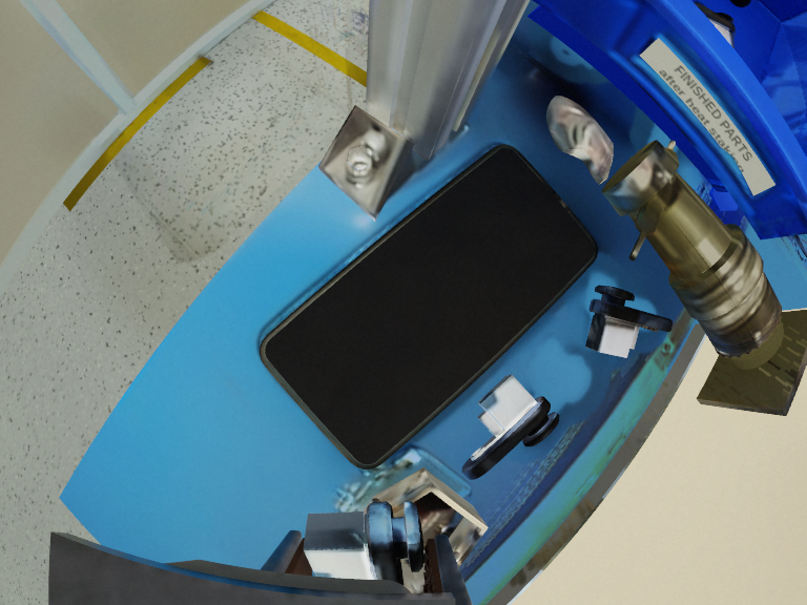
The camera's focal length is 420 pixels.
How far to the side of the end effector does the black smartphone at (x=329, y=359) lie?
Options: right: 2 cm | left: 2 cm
left: 2 cm
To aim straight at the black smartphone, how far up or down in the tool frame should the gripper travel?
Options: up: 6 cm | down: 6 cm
up: 6 cm
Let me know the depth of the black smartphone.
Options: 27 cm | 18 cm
18 cm
